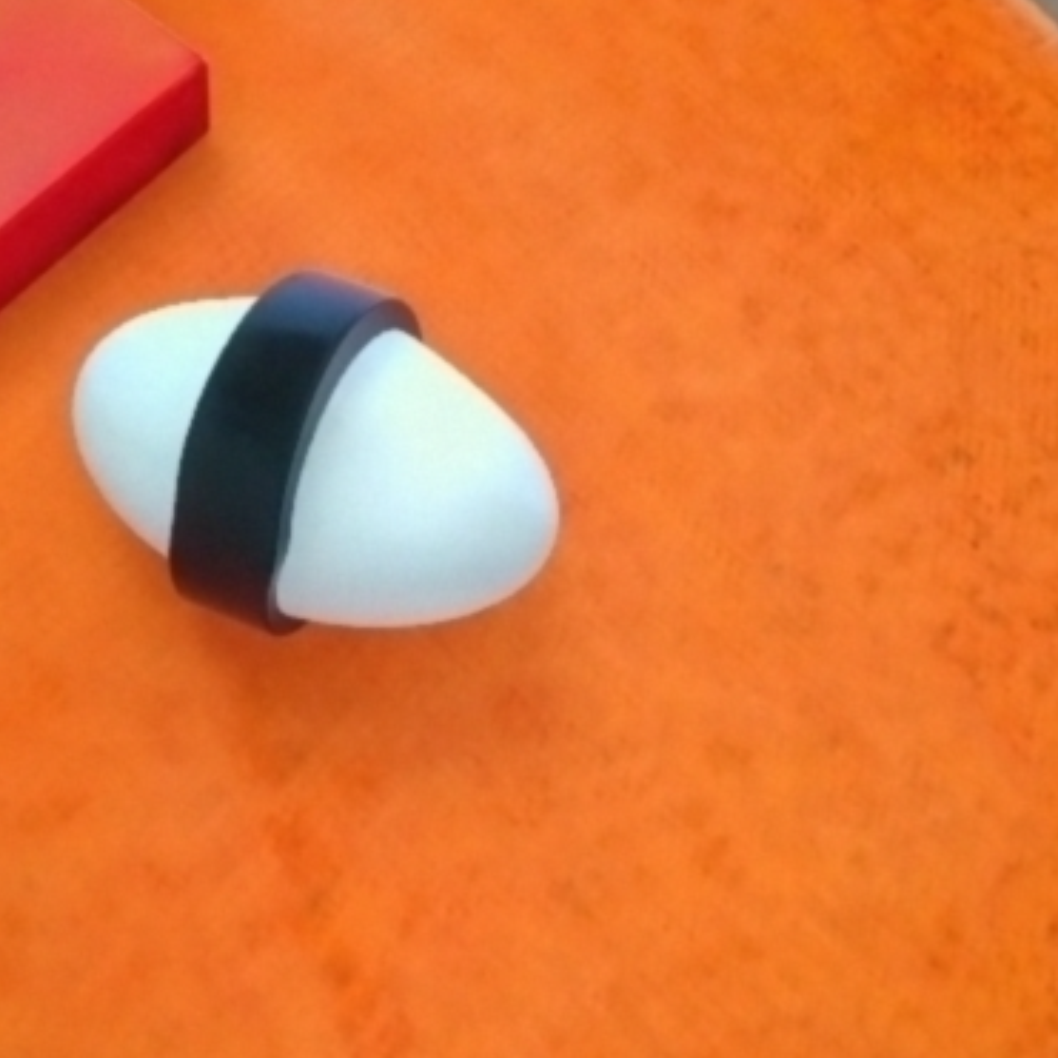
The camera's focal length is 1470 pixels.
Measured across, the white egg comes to 4.3 cm.
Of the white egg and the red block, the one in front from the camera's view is the white egg.
